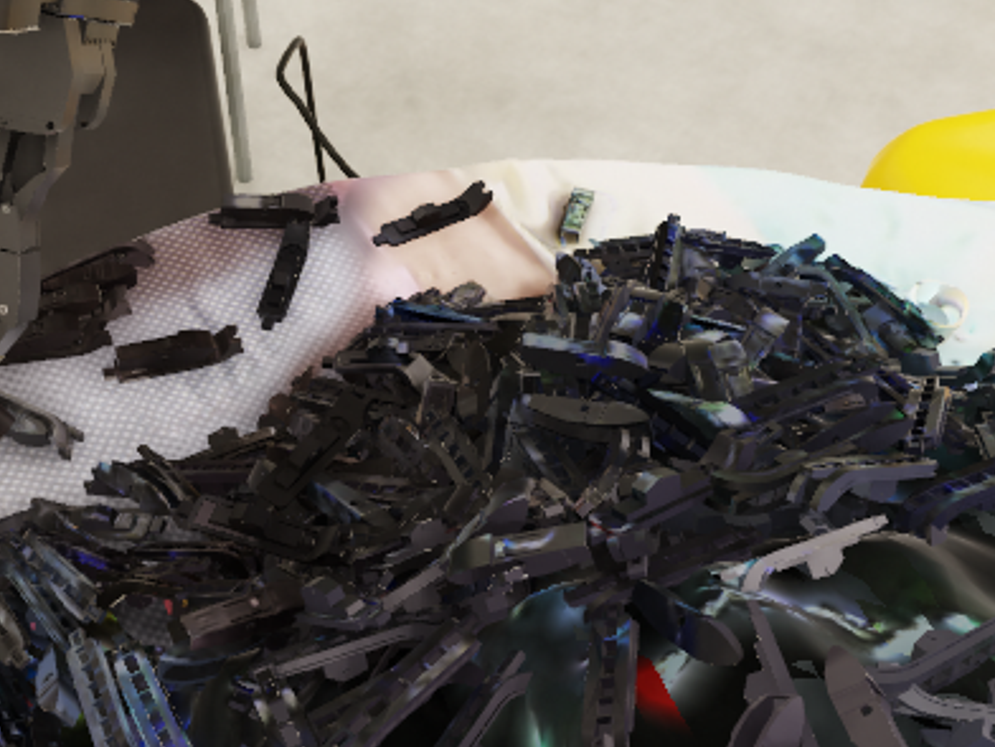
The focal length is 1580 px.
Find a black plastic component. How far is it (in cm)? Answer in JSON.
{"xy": [181, 341], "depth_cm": 84.9}
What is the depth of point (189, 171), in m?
1.640
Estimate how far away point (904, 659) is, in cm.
52.3
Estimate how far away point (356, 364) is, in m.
0.823
